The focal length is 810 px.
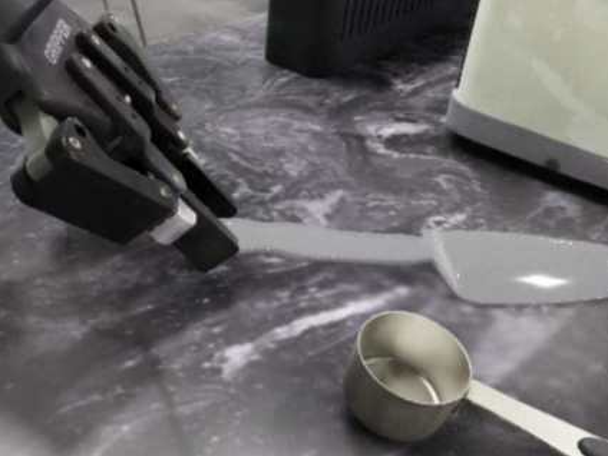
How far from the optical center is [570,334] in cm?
35.4

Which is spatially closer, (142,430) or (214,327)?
(142,430)

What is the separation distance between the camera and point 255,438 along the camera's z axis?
291mm

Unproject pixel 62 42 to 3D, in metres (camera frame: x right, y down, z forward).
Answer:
(-0.094, -0.072, 0.312)

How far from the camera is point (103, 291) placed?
1.155 ft

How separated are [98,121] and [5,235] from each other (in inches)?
4.35

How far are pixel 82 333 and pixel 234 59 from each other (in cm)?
30.0

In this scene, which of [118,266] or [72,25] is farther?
[118,266]

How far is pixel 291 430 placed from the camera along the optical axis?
0.296 m

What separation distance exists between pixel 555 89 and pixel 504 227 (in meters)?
0.080

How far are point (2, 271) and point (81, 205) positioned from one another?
9.6cm

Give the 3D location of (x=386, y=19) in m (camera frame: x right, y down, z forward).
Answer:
(0.059, -0.150, 0.587)

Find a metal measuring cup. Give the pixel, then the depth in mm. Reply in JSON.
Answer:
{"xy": [418, 389], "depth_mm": 314}

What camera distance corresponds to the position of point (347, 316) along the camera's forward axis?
35.2 centimetres

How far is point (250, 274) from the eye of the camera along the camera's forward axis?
1.217 ft

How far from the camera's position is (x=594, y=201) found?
451 mm

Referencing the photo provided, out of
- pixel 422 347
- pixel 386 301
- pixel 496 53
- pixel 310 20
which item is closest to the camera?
pixel 422 347

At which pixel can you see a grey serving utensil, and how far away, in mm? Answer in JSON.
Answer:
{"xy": [469, 253], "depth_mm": 392}

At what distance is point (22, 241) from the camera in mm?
377
